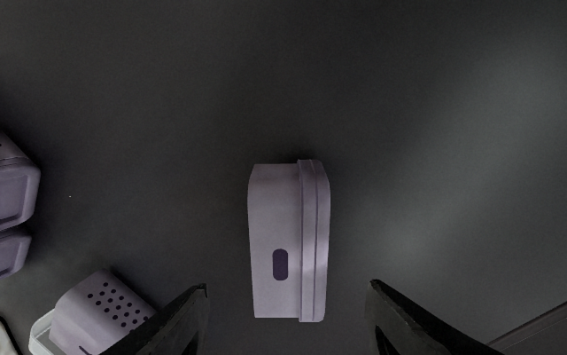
The end cap at (275, 211): offset from the fingertips, in the hand frame (inches)? A rough figure will do. Spell it out.
Answer: Zero inches to the left / one inch up / one inch forward
Tool tip moves 0.7 inches along its heading. Still short of the surface at (430, 241) afterwards? (yes/no)
Answer: Yes
Is the surface at (53, 265) found on the right side of the jaws from the camera's view? (yes/no)
Answer: No
State the lateral offset of the surface at (430, 241) with respect to the gripper tips. [inches] A rough figure will do. Spell it out.
Answer: Three inches to the right
How far to go forward till I'm level with the surface at (53, 265) (inches)? A rough figure will do. Spell it out.
Answer: Six inches
if the hand moves 1.9 inches straight ahead, does it still fall short of the surface at (299, 296)
(yes/no)
Answer: No
